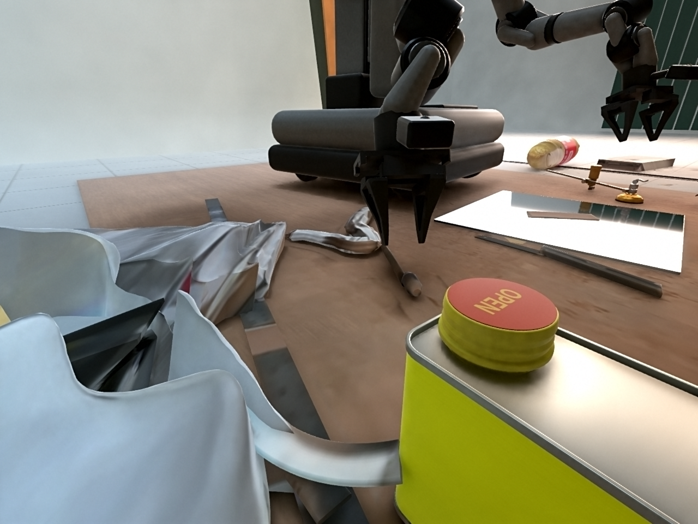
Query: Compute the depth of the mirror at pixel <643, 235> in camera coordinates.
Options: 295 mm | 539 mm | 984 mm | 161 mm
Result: 539 mm
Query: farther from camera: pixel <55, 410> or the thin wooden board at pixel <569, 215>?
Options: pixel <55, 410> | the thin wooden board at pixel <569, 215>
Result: the thin wooden board at pixel <569, 215>
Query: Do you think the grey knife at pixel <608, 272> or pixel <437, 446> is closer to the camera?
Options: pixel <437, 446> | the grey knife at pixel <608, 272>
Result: pixel <437, 446>
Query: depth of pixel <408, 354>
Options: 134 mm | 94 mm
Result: 134 mm
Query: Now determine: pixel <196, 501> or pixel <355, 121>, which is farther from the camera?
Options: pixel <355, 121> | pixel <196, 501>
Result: pixel <355, 121>
